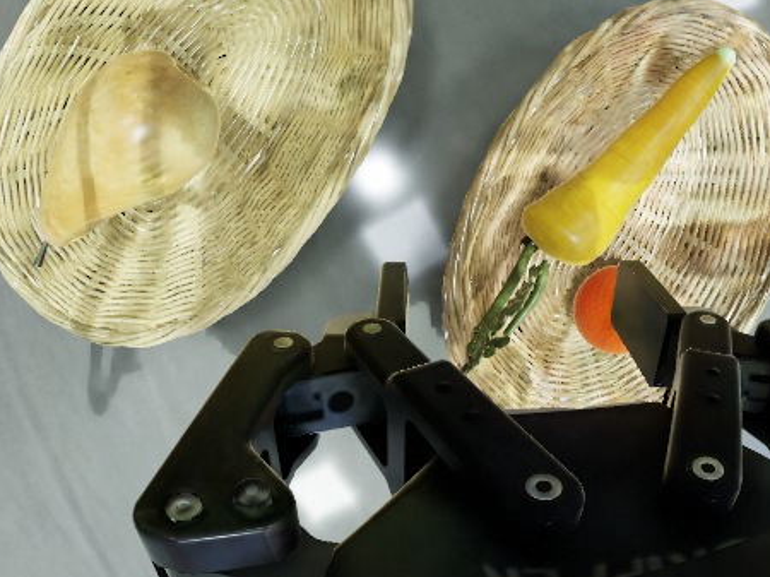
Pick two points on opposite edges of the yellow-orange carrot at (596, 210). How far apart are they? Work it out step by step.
Physical size ≈ 3.4 cm
Edges: (566, 179), (617, 232)
Size in pixels = √((617 - 566)² + (232 - 179)²) = 74 px
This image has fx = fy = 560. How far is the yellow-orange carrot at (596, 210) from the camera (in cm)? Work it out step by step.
Distance = focal length × physical size / size in pixels = 560 × 3.4 / 74 = 25.7 cm
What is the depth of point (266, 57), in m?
0.26
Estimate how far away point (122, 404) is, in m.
0.29
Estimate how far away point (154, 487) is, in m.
0.07
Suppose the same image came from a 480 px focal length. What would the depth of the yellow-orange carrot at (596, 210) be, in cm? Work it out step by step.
Distance = focal length × physical size / size in pixels = 480 × 3.4 / 74 = 22.1 cm
